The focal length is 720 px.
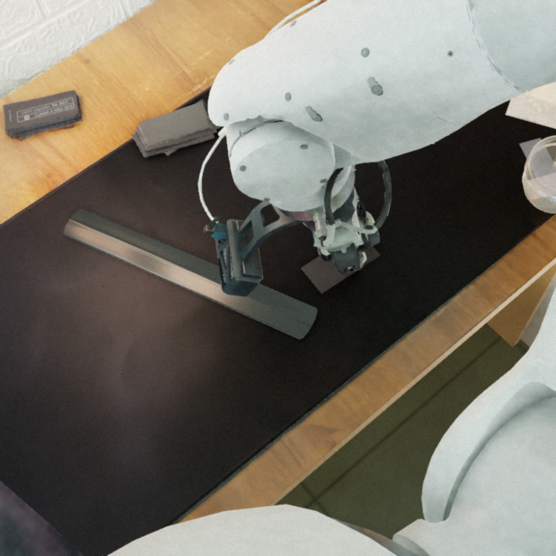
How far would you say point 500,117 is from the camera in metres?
0.844

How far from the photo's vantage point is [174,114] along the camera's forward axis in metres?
0.873

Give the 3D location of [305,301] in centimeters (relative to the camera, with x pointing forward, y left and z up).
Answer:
(75.9, -2.9, -2.5)

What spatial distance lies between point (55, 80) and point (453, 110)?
0.661 m

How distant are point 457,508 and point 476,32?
0.812 feet

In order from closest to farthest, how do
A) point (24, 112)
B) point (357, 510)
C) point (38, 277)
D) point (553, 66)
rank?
point (553, 66) < point (38, 277) < point (24, 112) < point (357, 510)

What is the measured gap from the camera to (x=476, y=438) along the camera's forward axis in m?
0.378

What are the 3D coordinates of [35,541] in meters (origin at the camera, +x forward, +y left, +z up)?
(0.093, 0.031, -0.034)

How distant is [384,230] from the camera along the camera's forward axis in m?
0.789

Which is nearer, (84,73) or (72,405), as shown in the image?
(72,405)

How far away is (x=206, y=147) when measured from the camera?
860mm

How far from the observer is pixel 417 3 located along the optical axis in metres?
0.394

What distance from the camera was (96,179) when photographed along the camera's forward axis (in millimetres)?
852

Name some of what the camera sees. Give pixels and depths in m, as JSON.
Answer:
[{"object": "grey ruler", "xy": [263, 300], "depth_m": 0.760}, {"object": "translucent label", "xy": [546, 173], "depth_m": 0.741}]

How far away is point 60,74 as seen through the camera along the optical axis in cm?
93.6

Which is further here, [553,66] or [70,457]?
[70,457]

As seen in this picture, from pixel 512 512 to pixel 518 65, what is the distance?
227mm

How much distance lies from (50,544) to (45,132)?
0.861 meters
